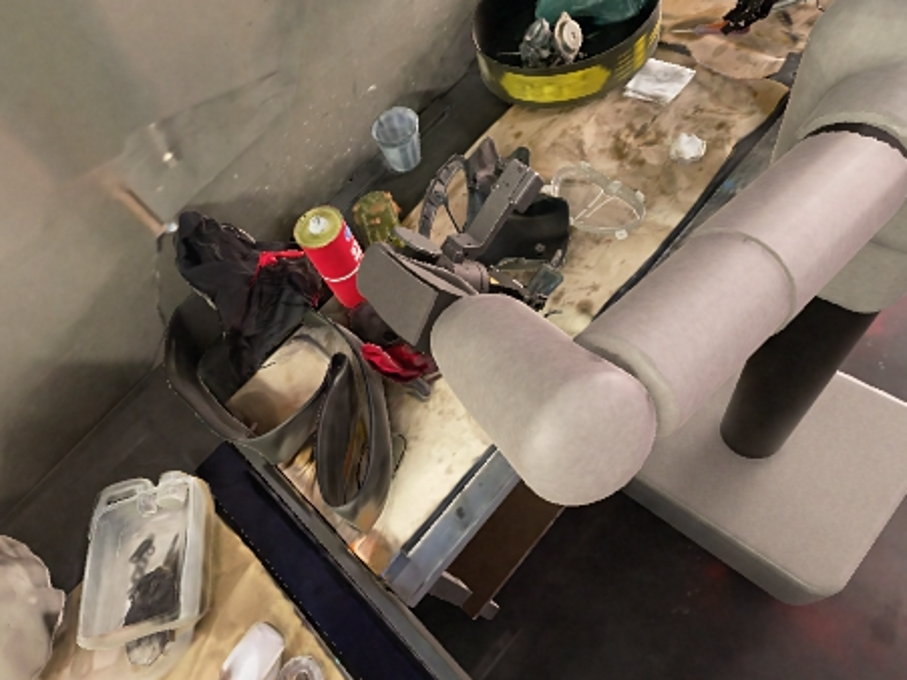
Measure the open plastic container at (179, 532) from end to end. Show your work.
Physical size: about 24.5 cm
Edges: (142, 637), (150, 480)
Apparent size = sqrt((150 - 142)^2 + (637 - 480)^2) = 157 px
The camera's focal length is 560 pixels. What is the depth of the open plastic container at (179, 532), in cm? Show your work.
Depth = focal length * physical size / apparent size = 560 * 24.5 / 157 = 87.4 cm
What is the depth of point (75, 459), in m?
1.093
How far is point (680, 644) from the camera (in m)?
1.350
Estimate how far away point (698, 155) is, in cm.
97.4
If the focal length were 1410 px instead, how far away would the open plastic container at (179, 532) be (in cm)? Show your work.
Depth = focal length * physical size / apparent size = 1410 * 24.5 / 157 = 220.0 cm
